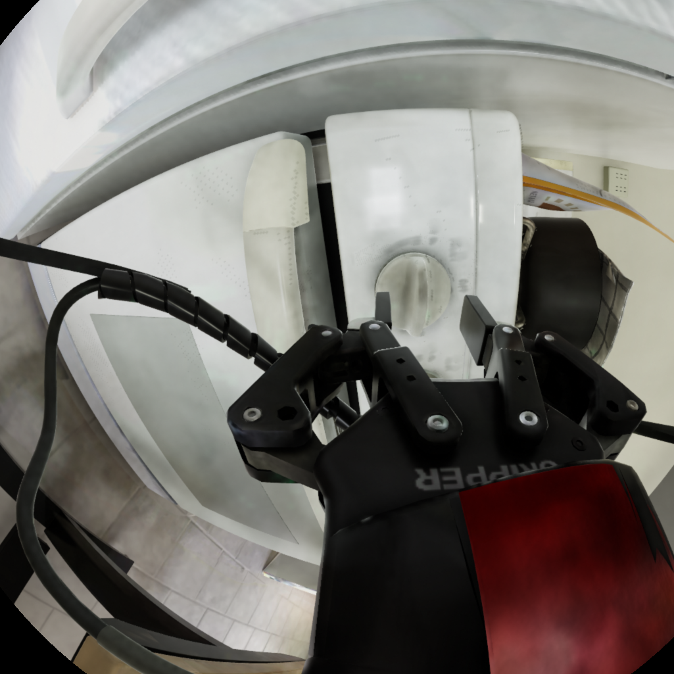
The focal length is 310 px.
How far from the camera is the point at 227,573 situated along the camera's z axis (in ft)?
3.776

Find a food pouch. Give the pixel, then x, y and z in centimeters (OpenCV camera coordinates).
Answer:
[554, 183], at (17.9, -12.6, 18.8)

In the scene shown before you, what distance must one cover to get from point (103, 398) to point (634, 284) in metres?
1.550

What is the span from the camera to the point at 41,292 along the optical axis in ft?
1.457

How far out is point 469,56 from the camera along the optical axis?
11.3cm

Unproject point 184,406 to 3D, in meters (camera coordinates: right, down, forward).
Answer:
(-0.199, 0.091, 0.364)

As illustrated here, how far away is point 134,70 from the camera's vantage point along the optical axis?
10.6 centimetres

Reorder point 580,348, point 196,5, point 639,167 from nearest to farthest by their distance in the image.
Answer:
point 196,5 < point 580,348 < point 639,167

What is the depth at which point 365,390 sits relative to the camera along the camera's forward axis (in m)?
0.122

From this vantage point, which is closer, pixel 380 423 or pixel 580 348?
pixel 380 423

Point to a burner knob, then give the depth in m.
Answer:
[418,274], 0.168 m

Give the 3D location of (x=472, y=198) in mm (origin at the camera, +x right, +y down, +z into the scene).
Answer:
(84, -85, 166)

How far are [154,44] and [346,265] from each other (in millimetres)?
190

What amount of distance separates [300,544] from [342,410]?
52.7 centimetres

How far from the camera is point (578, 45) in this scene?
0.068 m

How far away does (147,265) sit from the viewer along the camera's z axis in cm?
26.4

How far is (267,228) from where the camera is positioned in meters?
0.167

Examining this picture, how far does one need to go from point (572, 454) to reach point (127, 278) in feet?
0.508

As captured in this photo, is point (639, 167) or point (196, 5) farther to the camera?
point (639, 167)
